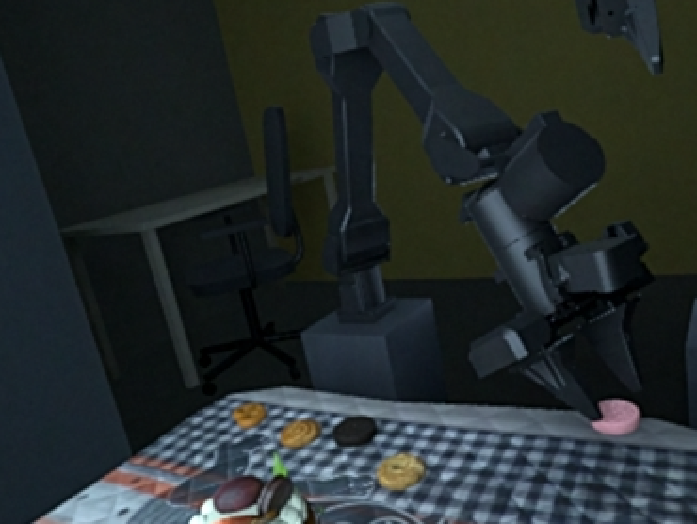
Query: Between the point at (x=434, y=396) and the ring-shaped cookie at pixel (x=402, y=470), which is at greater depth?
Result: The point at (x=434, y=396) lies farther out.
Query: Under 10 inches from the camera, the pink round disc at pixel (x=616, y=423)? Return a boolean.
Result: False
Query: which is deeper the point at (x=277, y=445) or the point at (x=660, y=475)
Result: Probably the point at (x=277, y=445).
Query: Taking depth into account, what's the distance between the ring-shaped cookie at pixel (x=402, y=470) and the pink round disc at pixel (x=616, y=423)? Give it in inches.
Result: My estimate is 6.9 inches.
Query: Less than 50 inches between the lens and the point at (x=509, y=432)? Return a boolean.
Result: True
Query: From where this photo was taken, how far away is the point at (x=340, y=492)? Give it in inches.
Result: The point at (x=340, y=492) sits about 19.0 inches away.
